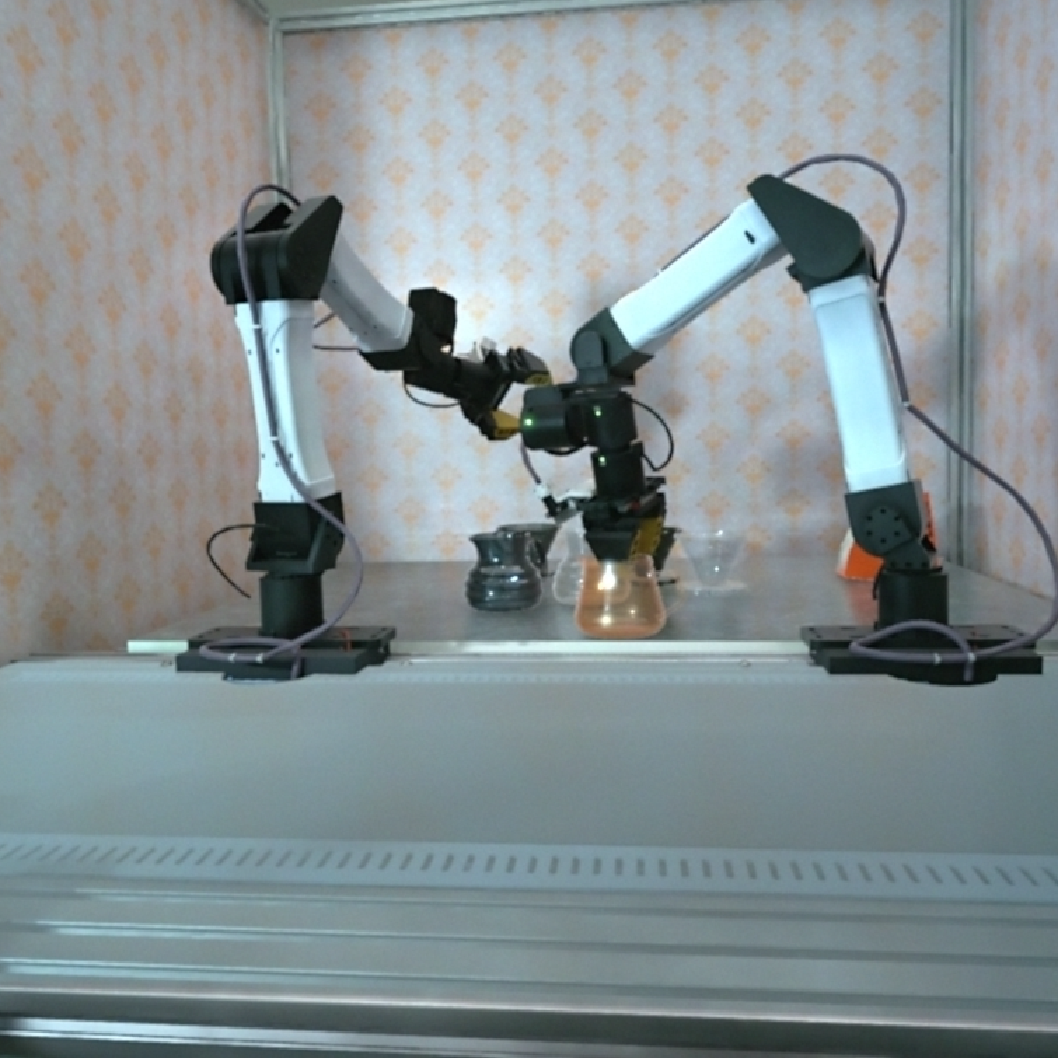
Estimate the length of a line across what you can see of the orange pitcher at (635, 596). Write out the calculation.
Real size ≈ 11.7 cm
Opposite edges: (579, 596), (686, 596)
Size in pixels = 686 - 579 = 107 px
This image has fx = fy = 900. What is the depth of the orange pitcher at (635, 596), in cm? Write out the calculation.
Depth = focal length · real size / size in pixels = 900 · 11.7 / 107 = 98.4 cm
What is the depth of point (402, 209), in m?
1.654
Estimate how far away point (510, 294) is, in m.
1.651
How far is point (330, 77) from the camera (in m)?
1.646
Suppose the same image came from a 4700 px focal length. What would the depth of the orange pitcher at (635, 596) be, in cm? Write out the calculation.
Depth = focal length · real size / size in pixels = 4700 · 11.7 / 107 = 513.9 cm
